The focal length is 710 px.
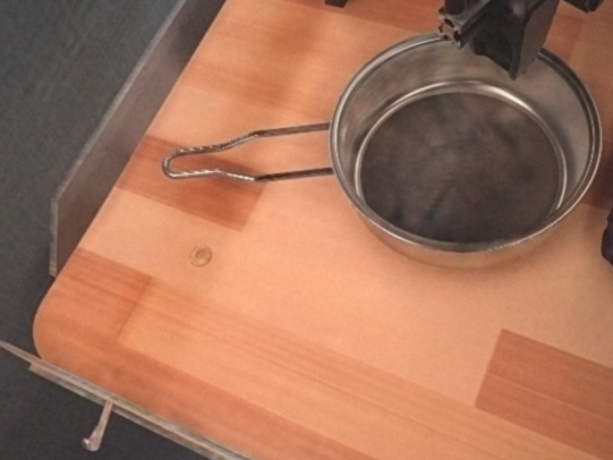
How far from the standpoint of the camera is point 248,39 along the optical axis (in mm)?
330

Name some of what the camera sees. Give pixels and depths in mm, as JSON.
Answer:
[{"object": "silver pot", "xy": [490, 167], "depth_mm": 281}]

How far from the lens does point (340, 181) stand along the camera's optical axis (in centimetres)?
25.6

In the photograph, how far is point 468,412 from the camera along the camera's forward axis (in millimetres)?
242

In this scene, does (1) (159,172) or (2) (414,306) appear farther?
(1) (159,172)

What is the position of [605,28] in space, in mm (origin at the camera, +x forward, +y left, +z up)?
(304, -127, 86)

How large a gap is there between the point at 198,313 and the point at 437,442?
3.95 inches

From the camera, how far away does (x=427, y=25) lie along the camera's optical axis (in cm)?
31.9

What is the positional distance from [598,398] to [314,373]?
0.317 ft

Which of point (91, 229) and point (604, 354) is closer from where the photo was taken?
point (604, 354)

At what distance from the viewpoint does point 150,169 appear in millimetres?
306

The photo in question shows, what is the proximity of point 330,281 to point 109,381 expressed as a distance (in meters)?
0.092

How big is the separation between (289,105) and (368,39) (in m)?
0.049

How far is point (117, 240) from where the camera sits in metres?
0.292

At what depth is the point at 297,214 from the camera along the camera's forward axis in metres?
0.285

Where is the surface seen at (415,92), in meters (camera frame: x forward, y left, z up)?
(0.301, -0.046, 0.058)

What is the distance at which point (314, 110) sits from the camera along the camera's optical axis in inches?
12.08

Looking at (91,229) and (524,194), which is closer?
(524,194)
